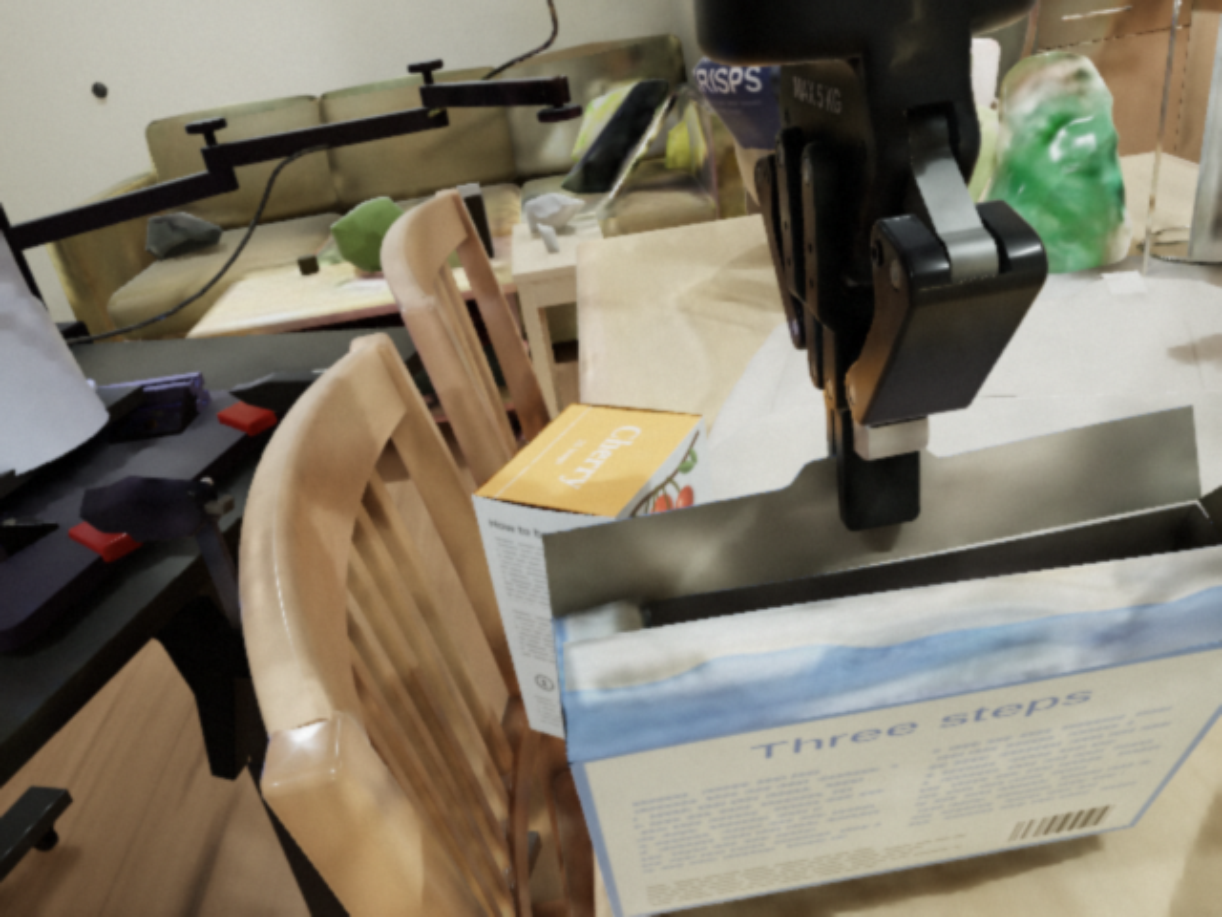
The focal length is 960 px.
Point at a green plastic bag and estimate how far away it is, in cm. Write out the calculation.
Pixel: (1089, 207)
Opposite edges: (1033, 55), (1067, 272)
Size in the image = √((1067 − 1033)² + (272 − 55)²) = 220 px
Physical size ≈ 21.3 cm
Distance from the camera = focal length × physical size / size in the image = 960 × 21.3 / 220 = 92.9 cm
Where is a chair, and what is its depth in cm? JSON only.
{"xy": [476, 425], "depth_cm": 79.9}
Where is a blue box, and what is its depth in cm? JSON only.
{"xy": [1045, 732], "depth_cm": 27.8}
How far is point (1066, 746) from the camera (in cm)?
28.7
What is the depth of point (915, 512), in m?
0.27
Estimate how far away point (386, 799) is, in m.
0.34
